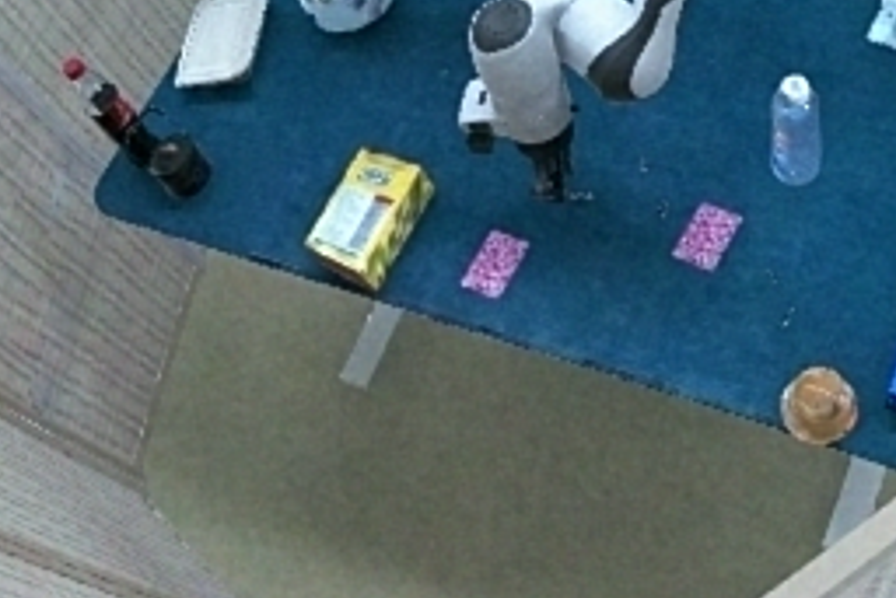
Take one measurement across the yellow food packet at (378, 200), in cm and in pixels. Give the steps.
Real size ≈ 17.2 cm
Opposite edges: (338, 272), (401, 161)
Size in the image = √((401 − 338)² + (272 − 161)²) = 128 px
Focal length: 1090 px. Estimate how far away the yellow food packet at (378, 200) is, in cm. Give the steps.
Depth = focal length × real size / size in the image = 1090 × 17.2 / 128 = 146.5 cm
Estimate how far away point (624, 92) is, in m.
1.11
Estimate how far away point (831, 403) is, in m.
1.22
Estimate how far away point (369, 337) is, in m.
2.27
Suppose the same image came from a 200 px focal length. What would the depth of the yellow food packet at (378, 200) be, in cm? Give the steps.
Depth = focal length × real size / size in the image = 200 × 17.2 / 128 = 26.9 cm
